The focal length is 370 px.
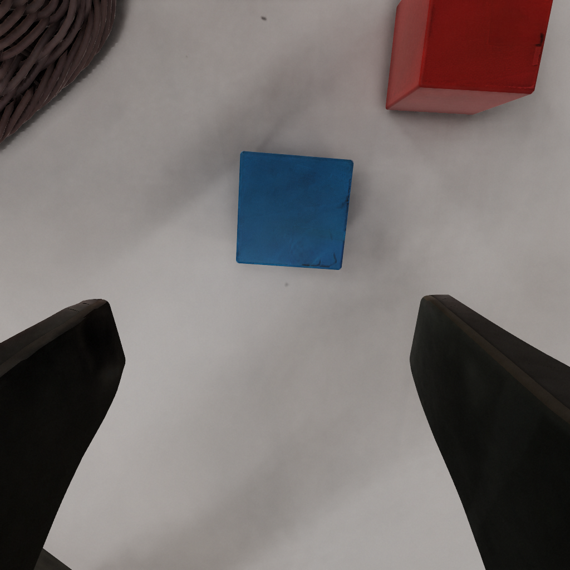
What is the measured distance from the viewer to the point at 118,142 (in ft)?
0.658

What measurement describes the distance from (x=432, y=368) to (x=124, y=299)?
19.4cm

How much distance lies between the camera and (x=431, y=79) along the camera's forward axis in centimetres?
15.2

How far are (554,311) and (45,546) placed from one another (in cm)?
39.4

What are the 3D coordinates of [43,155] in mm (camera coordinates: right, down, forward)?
(-133, -71, 201)

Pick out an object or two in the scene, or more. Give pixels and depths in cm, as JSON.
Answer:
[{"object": "blue cube", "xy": [295, 225], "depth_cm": 16.5}]

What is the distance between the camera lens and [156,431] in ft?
0.816

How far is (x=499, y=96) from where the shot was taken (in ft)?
0.527

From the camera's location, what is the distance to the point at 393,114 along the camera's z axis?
0.659ft

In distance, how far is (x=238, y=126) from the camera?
0.657ft

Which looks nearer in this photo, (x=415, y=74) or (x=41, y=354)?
(x=41, y=354)

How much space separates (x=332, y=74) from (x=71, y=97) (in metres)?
0.139

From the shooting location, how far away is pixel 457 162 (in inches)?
8.20

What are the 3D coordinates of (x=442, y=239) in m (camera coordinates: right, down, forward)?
(0.094, -0.027, 0.220)

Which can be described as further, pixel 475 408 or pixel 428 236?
pixel 428 236

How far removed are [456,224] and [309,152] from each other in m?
0.097

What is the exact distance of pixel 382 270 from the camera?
22.4 cm
